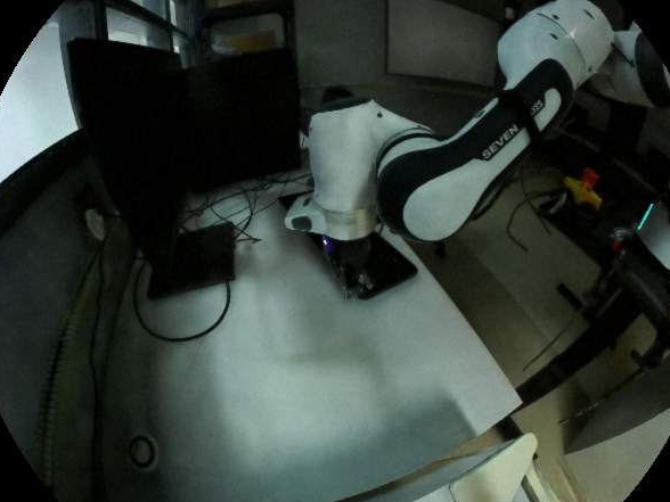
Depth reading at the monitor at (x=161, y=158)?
35.3 cm, roughly.

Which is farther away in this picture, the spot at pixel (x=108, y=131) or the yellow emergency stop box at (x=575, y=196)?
Probably the yellow emergency stop box at (x=575, y=196).

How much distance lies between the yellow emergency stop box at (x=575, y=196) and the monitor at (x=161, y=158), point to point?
Straight line: 83.4 cm.

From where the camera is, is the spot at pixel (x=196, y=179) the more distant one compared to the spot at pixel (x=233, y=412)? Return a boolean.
true

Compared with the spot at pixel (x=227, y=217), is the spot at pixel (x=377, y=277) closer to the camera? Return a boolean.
true

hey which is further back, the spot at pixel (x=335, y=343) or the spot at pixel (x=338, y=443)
The spot at pixel (x=335, y=343) is the farther one.

